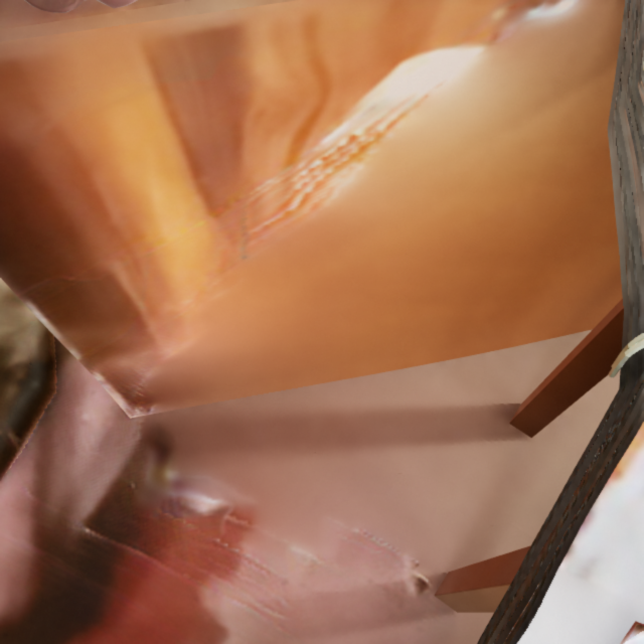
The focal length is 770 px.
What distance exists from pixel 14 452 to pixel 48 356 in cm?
14.1

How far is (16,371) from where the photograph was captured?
1.077m

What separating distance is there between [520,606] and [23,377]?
3.066 ft

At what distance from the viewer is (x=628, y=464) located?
268 mm

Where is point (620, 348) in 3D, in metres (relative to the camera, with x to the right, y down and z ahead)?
(0.293, 0.026, 0.756)

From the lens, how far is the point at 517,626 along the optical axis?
0.879 ft

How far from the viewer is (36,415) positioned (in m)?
1.093

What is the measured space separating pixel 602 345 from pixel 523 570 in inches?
19.97

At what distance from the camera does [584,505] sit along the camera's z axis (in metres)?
0.280

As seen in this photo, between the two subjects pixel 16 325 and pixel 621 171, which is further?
pixel 16 325

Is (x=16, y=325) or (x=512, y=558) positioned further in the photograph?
(x=16, y=325)

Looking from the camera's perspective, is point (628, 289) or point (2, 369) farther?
point (2, 369)

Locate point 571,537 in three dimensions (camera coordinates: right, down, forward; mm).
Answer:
(88, 76, 272)

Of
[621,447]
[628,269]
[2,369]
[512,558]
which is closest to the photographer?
[621,447]

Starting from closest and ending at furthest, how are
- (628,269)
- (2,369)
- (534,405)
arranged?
(628,269) → (534,405) → (2,369)

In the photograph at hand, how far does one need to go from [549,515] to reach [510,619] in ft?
0.203

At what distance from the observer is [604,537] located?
10.23 inches

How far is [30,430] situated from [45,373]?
8.2 centimetres

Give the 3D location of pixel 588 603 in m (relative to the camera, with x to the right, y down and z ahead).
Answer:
(0.088, 0.093, 0.254)

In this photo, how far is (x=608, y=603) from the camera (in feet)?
0.829

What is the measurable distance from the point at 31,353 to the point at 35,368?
2.2 centimetres

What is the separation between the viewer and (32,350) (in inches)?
43.05

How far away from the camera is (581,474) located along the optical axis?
32.8 centimetres
